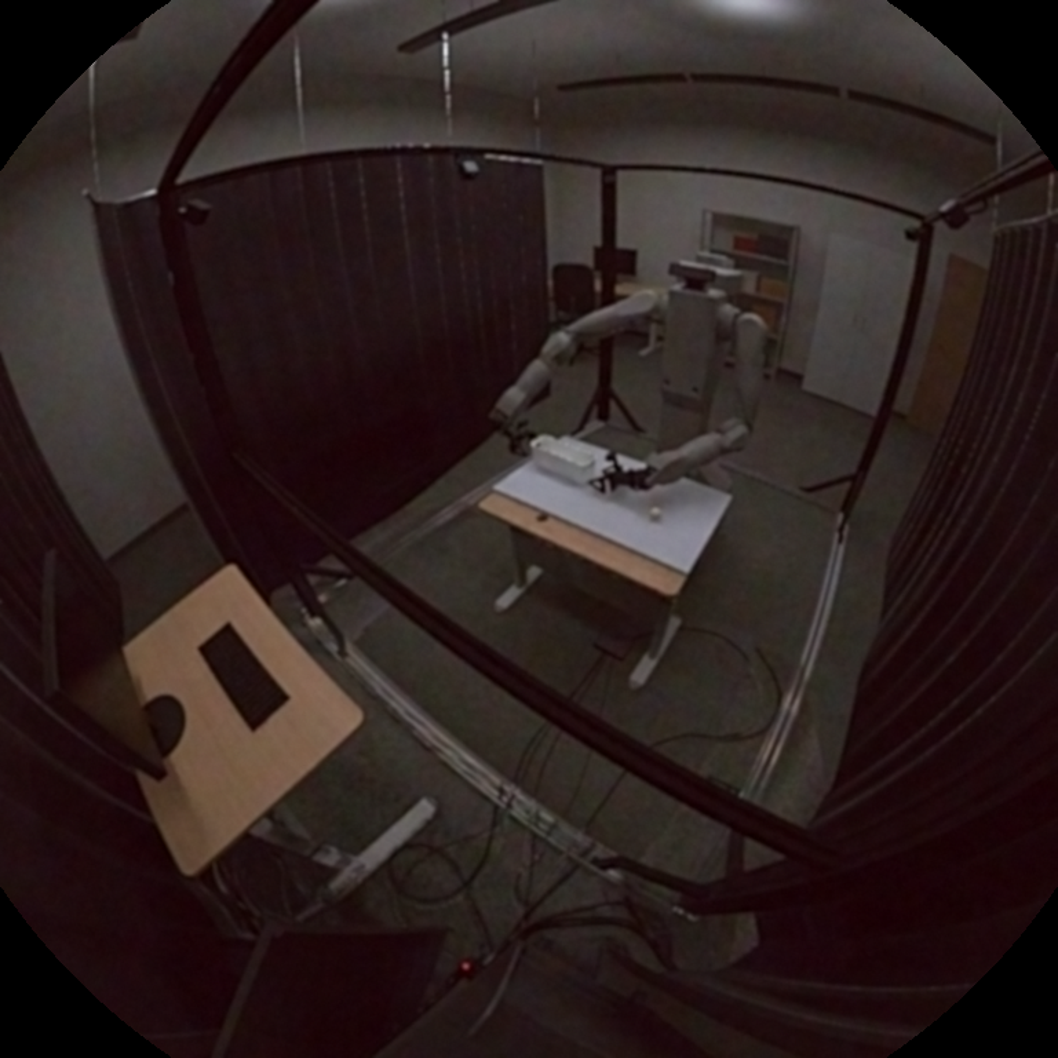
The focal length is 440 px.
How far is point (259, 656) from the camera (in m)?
0.95
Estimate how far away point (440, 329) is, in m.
2.39
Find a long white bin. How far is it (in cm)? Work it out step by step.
Location: (562, 463)
Opposite edges: (531, 447), (593, 471)
Span in the image = √((593 − 531)² + (471 − 447)²) = 66 px
Physical span ≈ 27.2 cm
Depth = focal length × physical span ÷ span in the image = 440 × 27.2 ÷ 66 = 181.3 cm
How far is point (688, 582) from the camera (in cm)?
209.1
